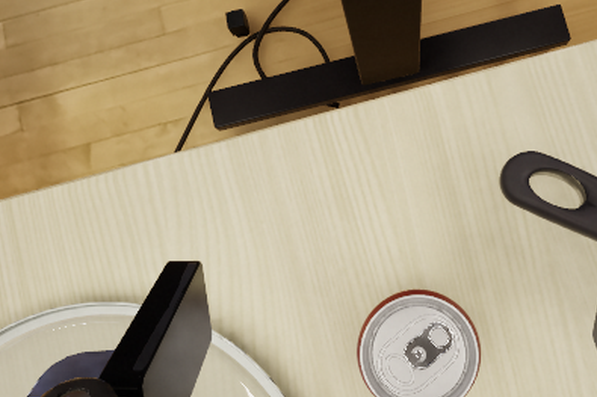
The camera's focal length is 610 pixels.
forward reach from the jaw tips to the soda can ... 9.7 centimetres
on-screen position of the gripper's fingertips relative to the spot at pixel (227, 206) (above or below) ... below
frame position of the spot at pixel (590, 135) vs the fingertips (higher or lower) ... higher
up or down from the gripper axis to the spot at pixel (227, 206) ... down
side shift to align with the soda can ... 1.9 centimetres right
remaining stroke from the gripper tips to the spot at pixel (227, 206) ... 22.9 centimetres
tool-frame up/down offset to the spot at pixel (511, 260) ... 12.2 centimetres down
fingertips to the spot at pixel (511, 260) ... 24.8 centimetres
